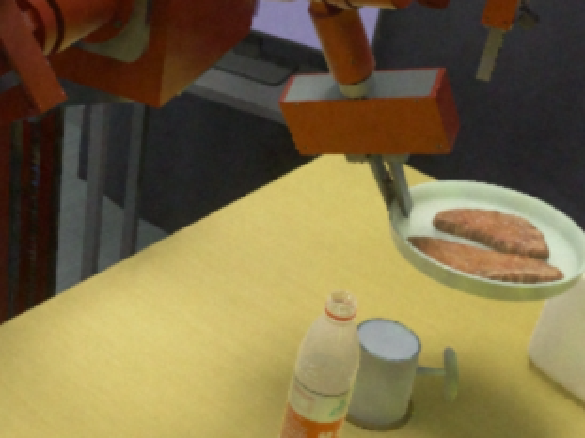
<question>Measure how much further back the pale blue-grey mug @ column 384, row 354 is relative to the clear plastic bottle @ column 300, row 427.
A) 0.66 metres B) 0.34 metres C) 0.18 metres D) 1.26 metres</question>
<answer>C</answer>
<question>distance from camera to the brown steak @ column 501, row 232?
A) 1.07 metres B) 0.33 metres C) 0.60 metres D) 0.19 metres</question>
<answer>A</answer>
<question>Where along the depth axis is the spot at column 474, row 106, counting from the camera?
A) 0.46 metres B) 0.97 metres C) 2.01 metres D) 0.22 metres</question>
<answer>C</answer>
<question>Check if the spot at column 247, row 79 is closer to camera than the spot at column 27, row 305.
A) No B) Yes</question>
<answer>A</answer>
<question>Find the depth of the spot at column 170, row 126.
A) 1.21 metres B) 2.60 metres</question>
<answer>B</answer>
